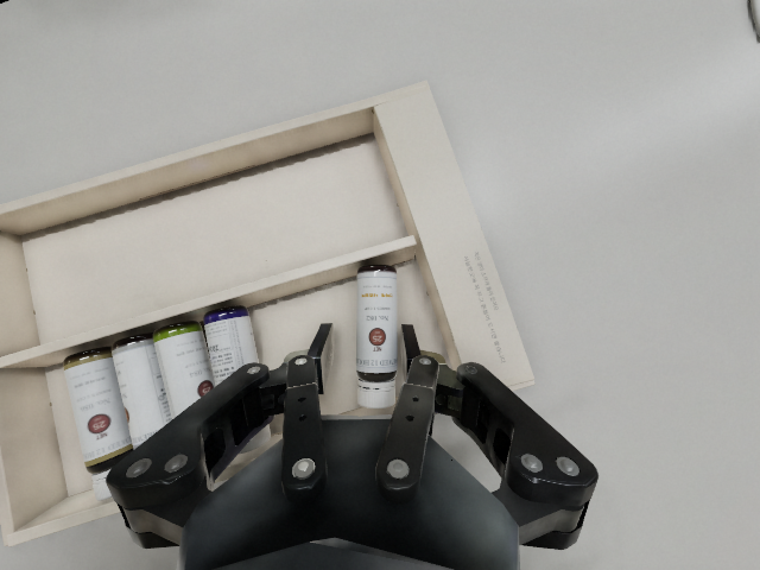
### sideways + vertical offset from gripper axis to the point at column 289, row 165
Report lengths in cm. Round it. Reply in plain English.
In the gripper frame, pointing the fingers straight at the point at column 289, row 165 calls for a shift of 5 cm to the left and 10 cm up.

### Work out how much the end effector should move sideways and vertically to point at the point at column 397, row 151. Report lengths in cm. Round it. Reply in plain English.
2 cm to the right and 11 cm up, roughly.

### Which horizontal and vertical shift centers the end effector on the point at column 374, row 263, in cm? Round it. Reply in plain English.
Adjust 0 cm to the right and 4 cm up.

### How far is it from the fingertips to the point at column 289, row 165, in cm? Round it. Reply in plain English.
The point at column 289, row 165 is 12 cm away.

